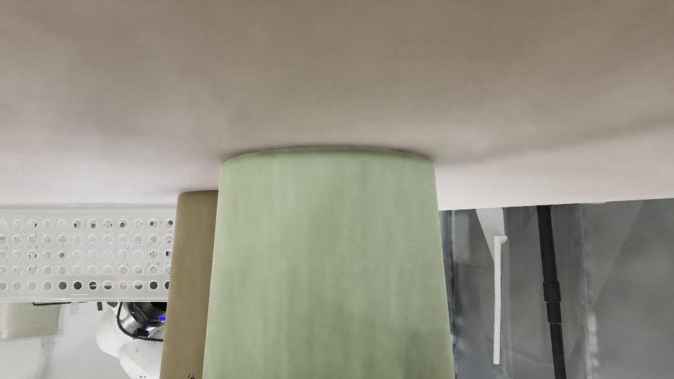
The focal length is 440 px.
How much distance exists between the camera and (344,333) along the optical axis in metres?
0.102

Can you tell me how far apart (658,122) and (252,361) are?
3.92 inches

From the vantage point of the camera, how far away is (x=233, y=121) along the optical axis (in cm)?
8.4

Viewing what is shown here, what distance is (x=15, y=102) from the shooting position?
70 mm

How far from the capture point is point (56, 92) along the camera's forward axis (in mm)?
65

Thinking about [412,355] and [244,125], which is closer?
[244,125]

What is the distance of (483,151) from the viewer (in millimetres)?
119

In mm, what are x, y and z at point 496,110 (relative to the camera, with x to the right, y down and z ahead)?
(27, -14, 77)

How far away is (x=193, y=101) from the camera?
0.229 feet

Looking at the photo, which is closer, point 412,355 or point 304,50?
point 304,50

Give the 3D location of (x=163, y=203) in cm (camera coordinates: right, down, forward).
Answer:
(-14.0, 1.1, 35.7)

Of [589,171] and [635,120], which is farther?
[589,171]

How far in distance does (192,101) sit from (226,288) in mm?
59

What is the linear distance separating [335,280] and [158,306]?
696 mm

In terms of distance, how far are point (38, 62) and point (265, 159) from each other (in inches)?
2.42

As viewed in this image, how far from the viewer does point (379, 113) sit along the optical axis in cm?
7.8

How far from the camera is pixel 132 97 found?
0.068 m

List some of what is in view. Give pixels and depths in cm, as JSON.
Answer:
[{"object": "white plastic basket", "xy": [82, 279], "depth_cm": 34.5}]
